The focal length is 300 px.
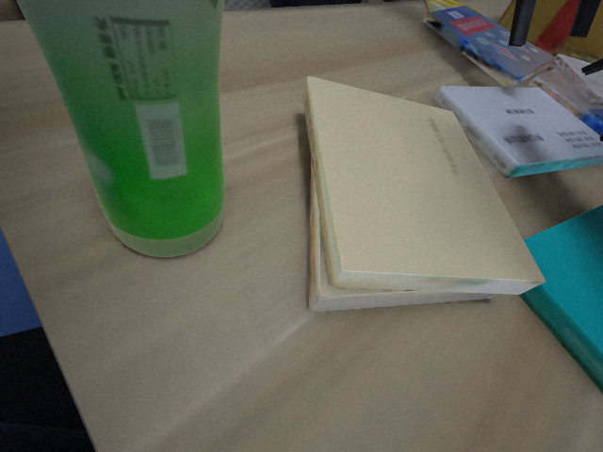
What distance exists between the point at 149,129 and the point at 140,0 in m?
0.040

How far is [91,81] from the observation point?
3.51 inches

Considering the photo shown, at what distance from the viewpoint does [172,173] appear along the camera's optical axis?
0.123 metres

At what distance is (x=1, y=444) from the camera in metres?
0.117

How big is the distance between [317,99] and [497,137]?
0.695ft

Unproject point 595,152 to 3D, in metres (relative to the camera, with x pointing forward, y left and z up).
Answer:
(0.349, -0.346, 0.087)

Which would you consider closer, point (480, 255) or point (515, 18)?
point (480, 255)

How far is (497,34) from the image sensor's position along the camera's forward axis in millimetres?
548

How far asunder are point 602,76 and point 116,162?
29.67 inches

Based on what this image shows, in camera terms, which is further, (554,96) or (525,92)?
(554,96)

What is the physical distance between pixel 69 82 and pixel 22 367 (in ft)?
1.499

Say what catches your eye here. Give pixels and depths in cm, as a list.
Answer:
- white booklet [518, 140]: 32.1 cm
- beige booklet [382, 182]: 19.3 cm
- blue patterned book [474, 26]: 54.2 cm

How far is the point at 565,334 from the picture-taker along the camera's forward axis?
198 millimetres

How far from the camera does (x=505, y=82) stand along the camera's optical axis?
1.479 ft

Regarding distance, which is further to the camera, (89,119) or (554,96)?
(554,96)

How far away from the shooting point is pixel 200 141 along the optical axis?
0.122 m

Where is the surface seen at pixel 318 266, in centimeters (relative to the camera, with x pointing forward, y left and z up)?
(16.9, -1.0, -2.3)

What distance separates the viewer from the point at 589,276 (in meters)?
0.220
